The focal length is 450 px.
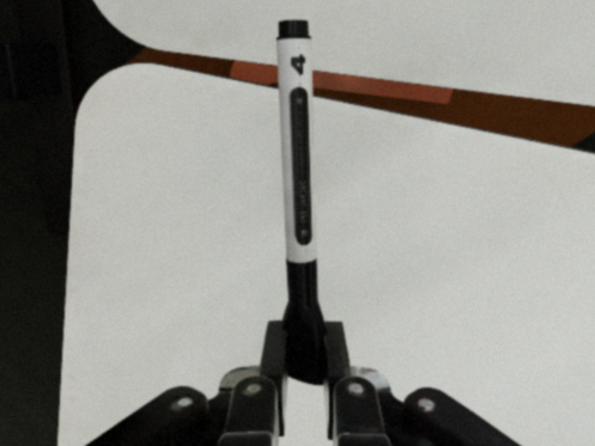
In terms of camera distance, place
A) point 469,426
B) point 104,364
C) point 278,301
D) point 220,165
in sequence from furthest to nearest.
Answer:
point 104,364, point 278,301, point 220,165, point 469,426

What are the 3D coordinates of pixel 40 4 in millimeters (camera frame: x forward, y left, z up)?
(724, 407, 347)

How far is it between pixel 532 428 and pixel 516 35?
0.243 metres

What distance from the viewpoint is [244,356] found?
283 mm

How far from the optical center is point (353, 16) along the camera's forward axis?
0.213 m

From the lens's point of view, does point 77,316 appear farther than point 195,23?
Yes

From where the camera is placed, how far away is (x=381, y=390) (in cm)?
13.4

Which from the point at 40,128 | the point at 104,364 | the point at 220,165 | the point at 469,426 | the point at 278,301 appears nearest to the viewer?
the point at 469,426

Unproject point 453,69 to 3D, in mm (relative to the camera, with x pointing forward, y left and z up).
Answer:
(220, -76, 75)

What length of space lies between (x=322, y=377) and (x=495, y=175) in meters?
0.145

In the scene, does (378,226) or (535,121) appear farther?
(535,121)

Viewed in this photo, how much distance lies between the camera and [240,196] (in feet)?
0.810

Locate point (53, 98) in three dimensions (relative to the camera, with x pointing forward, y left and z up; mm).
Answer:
(776, 413, 211)

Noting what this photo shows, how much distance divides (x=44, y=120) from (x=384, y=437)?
0.853 meters

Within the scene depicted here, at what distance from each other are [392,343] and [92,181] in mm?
196

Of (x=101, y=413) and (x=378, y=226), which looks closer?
(x=378, y=226)

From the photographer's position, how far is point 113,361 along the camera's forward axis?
288 mm

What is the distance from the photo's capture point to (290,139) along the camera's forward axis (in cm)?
14.0

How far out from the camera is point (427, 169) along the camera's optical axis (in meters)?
0.237

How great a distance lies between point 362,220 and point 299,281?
0.104m

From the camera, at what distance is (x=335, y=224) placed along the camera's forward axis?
0.250 meters

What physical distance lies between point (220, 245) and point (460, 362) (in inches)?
6.41

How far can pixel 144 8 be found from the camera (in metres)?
0.216
